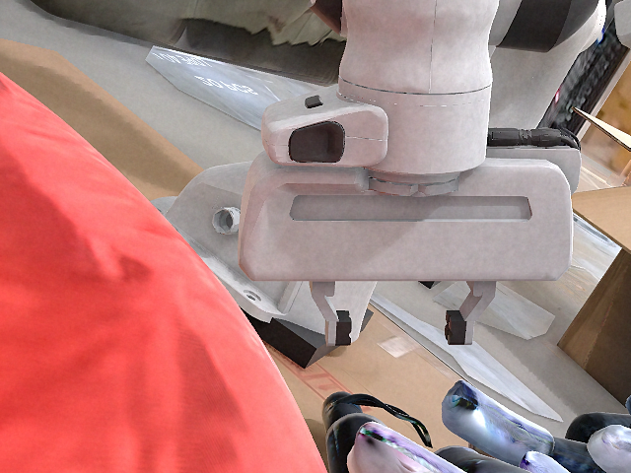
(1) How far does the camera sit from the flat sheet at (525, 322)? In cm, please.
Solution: 151.4 cm
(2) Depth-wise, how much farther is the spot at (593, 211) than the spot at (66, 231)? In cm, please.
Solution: 98.3 cm
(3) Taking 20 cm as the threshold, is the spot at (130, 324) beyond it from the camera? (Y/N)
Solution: Y
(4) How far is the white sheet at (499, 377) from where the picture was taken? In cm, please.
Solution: 125.8 cm
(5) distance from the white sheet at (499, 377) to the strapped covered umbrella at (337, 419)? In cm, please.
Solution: 43.7 cm
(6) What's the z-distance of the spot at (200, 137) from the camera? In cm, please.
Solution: 149.7 cm
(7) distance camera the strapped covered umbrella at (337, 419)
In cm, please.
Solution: 85.9 cm
